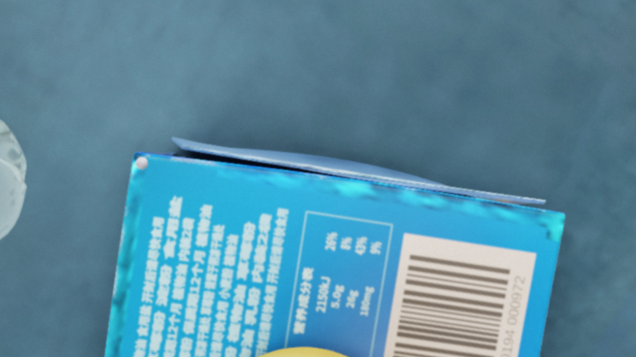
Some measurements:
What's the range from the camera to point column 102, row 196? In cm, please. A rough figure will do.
22 cm
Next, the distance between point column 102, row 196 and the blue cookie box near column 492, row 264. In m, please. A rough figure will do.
0.11 m
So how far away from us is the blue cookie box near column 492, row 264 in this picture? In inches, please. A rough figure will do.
7 in
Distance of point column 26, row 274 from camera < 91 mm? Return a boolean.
False
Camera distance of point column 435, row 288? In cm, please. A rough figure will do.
17 cm
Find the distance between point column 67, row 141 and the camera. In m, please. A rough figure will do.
0.22 m
